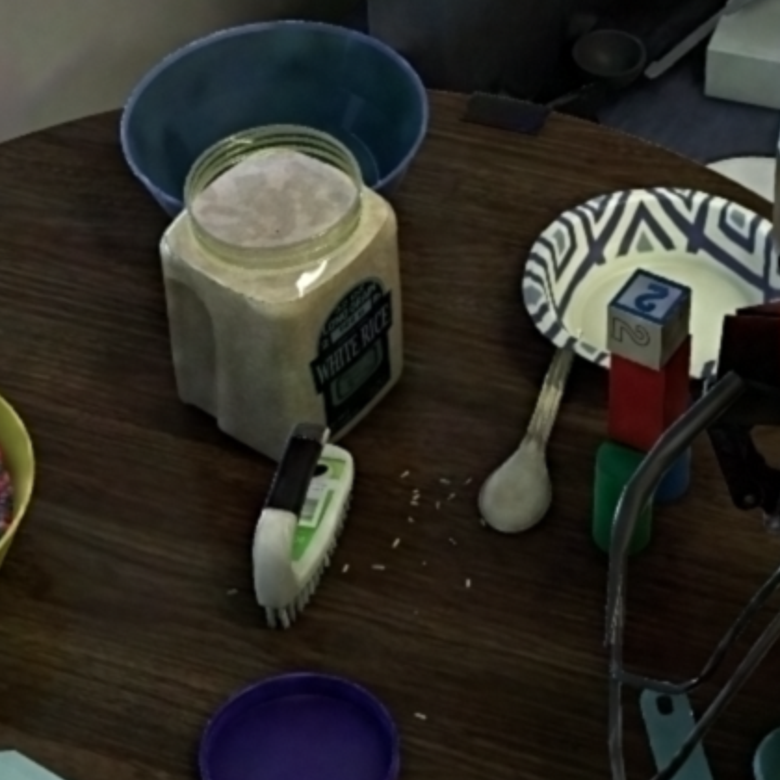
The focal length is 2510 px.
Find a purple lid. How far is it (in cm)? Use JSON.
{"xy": [268, 760], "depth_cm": 120.9}
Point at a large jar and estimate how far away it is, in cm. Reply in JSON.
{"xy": [251, 260], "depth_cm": 124.9}
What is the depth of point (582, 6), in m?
2.52
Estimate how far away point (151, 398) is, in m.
1.39
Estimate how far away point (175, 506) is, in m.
1.33
